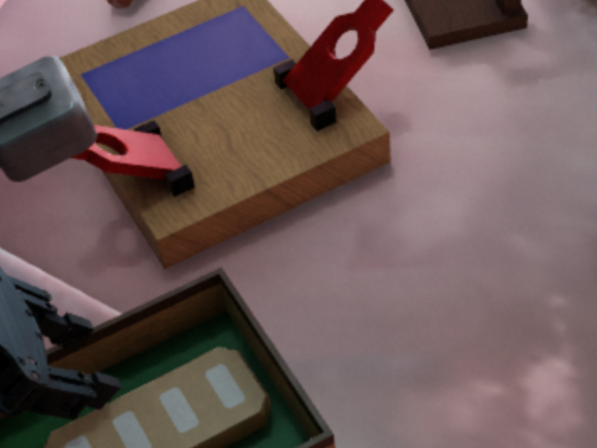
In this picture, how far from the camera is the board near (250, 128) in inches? 35.5
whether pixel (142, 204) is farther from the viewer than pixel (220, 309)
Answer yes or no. Yes
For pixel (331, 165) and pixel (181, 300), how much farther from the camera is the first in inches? 7.2
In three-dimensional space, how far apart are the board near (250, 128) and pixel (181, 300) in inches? 9.5
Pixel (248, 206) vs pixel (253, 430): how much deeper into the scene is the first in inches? 7.9
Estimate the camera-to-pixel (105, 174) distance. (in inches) 36.3
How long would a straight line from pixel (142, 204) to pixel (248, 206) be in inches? 3.1
